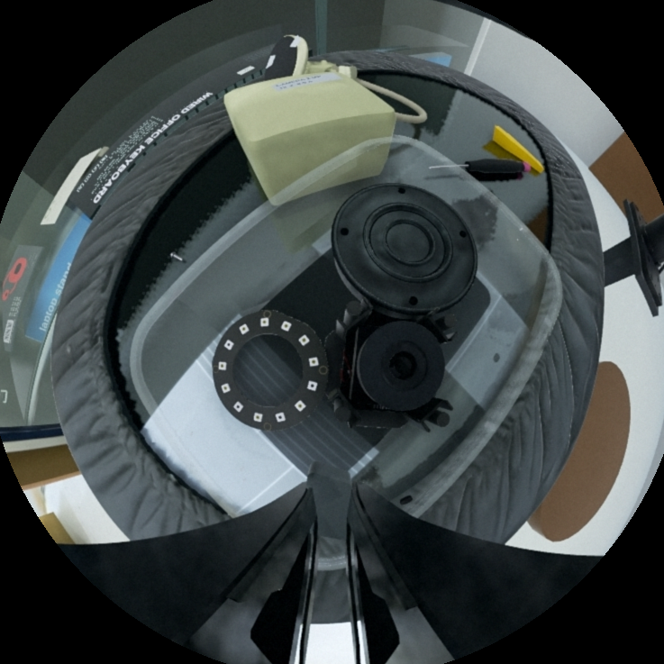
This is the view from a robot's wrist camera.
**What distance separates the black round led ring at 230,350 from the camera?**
about 11 centimetres

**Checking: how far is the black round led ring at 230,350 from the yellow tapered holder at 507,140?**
about 30 centimetres

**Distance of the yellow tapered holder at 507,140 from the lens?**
about 14 centimetres

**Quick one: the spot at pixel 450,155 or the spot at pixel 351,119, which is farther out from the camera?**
the spot at pixel 450,155

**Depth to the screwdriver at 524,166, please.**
about 13 centimetres

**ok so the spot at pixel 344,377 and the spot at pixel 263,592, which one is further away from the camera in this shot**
the spot at pixel 344,377

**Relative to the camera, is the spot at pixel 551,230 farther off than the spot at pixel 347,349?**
yes

